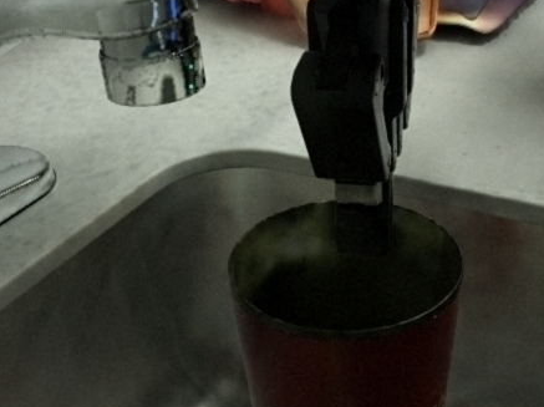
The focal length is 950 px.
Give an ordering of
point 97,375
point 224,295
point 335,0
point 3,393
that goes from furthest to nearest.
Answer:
point 224,295 > point 97,375 > point 3,393 > point 335,0

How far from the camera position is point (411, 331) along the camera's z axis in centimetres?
32.1

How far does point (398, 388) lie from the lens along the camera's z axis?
1.096 ft

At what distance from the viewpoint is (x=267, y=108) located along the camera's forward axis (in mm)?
513

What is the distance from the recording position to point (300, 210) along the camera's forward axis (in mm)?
388

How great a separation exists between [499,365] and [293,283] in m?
0.136

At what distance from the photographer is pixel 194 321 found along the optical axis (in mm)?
531

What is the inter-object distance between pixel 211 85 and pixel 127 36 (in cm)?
34.7

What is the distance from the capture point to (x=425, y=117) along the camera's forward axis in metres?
0.492

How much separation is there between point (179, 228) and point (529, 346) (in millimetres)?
187

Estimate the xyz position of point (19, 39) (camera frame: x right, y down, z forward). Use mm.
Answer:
(-57, -37, 220)

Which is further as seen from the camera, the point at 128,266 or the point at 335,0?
the point at 128,266

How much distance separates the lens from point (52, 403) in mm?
437

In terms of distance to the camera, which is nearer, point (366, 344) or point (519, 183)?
point (366, 344)

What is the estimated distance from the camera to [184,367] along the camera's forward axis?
0.529 metres

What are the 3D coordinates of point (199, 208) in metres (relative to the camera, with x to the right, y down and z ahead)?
(-0.038, 0.003, 0.501)

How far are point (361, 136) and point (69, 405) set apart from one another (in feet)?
0.703
